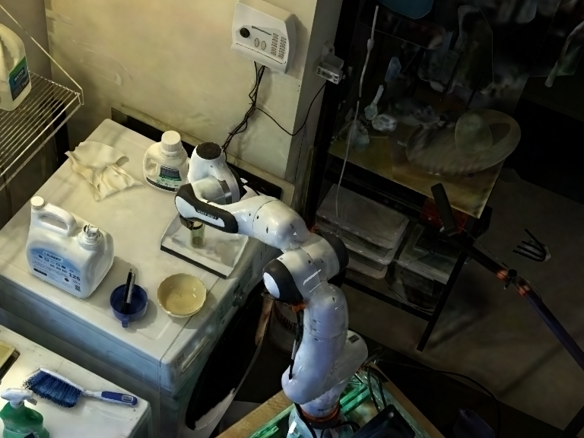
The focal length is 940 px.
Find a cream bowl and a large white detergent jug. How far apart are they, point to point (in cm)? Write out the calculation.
Cream bowl: pixel (180, 290), depth ~ 278.0 cm
Large white detergent jug: pixel (78, 269), depth ~ 262.7 cm
Offset across the image ~ 27.5 cm
Depth offset = 278.0 - 262.7 = 15.3 cm
Total distance = sqrt(offset across the image**2 + depth offset**2) = sqrt(27.5**2 + 15.3**2) = 31.5 cm
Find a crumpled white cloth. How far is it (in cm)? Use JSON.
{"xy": [96, 159], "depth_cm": 302.4}
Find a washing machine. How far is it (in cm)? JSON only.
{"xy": [211, 387], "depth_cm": 297.2}
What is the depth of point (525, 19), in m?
3.02
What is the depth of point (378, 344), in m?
3.94
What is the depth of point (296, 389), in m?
2.36
